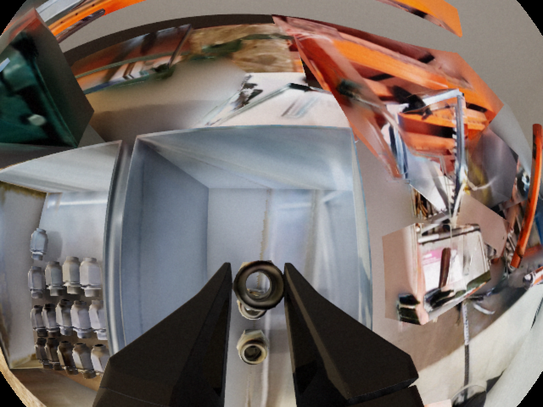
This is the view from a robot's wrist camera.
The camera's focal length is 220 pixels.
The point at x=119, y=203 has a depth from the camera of 110 mm.
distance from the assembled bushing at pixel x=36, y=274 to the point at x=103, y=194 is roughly 159 mm
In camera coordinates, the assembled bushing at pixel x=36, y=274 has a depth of 161 mm.
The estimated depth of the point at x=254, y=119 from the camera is 271 mm.
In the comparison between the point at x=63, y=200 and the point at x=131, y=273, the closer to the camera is the point at x=131, y=273.
